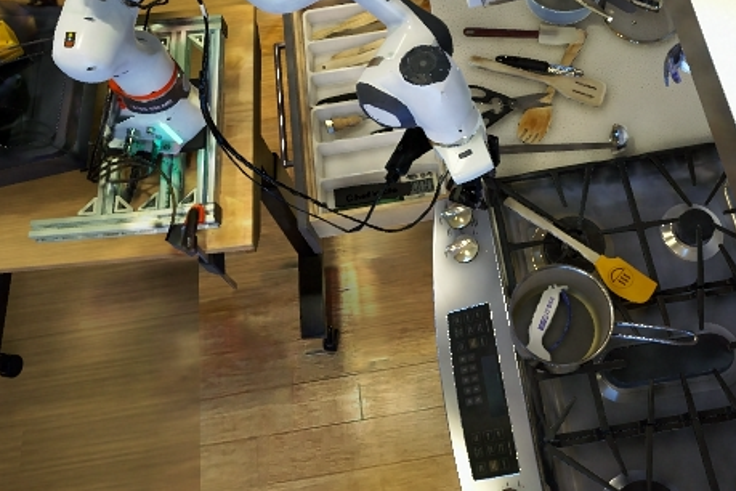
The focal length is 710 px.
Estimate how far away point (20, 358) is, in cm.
224.9
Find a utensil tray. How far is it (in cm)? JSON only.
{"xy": [315, 48], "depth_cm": 173.5}
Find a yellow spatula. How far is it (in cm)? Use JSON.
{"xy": [619, 281], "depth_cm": 125.6}
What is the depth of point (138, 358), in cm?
225.2
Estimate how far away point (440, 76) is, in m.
0.949
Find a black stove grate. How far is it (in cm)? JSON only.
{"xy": [515, 194], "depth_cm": 134.7}
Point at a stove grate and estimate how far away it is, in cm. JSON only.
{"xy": [547, 451], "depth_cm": 116.0}
